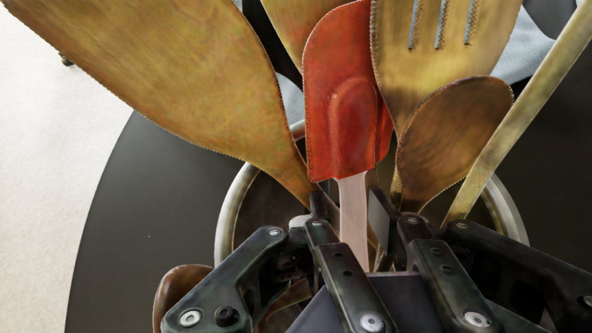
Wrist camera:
Tell me whether the point at <145, 300> is left or right of the end effector.
Answer:
Left
how much distance between gripper fingers and the point at <215, 196>
(in metres) A rough figure will do.
Answer:
Roughly 0.21 meters
hmm, the point at <218, 208>... left of my hand or right?
Answer:
Left
As viewed from the wrist camera, by how much is the point at <145, 300> above or below the gripper's line, in metres? A rough figure will do.
Answer:
0.15 meters down
